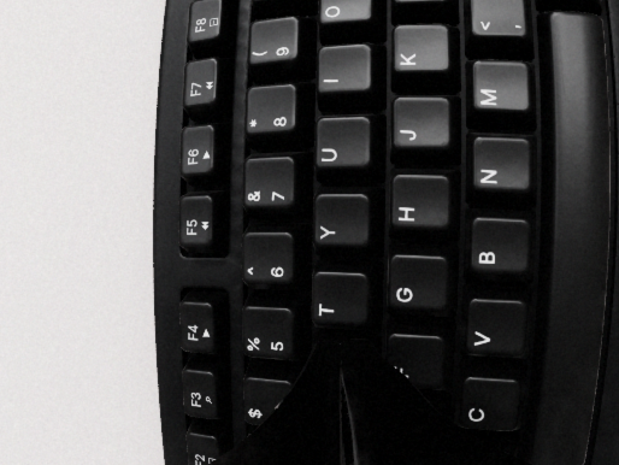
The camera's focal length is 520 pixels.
How far off are the gripper fingertips from the point at (585, 127)? Tell me briefly.
Approximately 3.4 in.
Along the approach vector, what's the offset from the TCP to the point at (414, 210)? Tell me briefly.
About 0.4 in along the axis.
The point at (414, 210), left of the hand or right of it? Tell me briefly.
Should be right.
To center the gripper's aim on the point at (414, 210), which vertical direction in the camera picture? Tell me briefly.
Direction: up.
